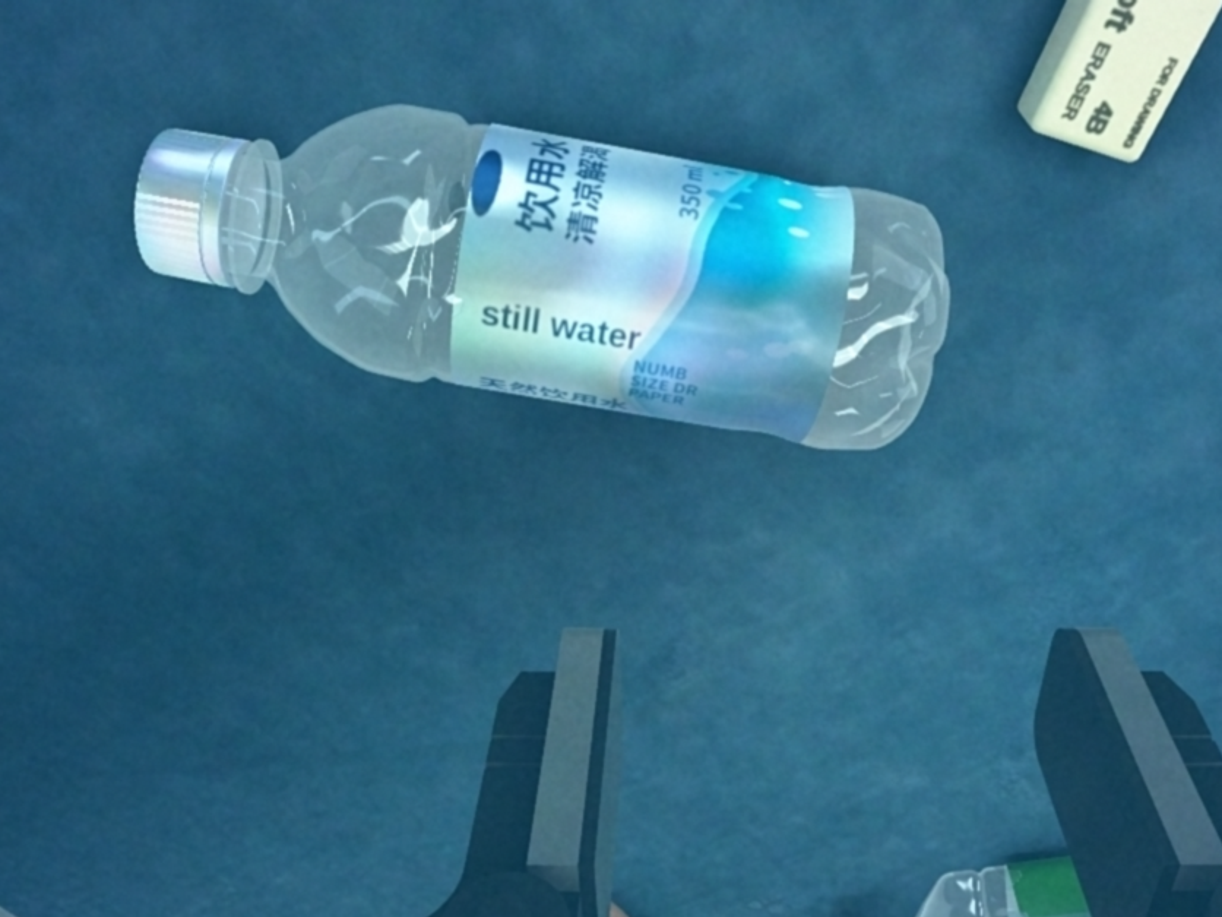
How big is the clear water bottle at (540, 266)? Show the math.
Actual size ≈ 14.8 cm
Endpoints: (223, 208), (942, 340)
Apparent size = √((942 - 223)² + (340 - 208)²) = 731 px
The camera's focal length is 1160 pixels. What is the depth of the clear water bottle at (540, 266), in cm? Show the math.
Depth = focal length × actual size / apparent size = 1160 × 14.8 / 731 = 23.5 cm
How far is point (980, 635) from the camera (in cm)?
35.2
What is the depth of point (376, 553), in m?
0.335
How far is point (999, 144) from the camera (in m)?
0.267
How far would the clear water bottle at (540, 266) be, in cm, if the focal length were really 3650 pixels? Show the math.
Depth = focal length × actual size / apparent size = 3650 × 14.8 / 731 = 73.9 cm
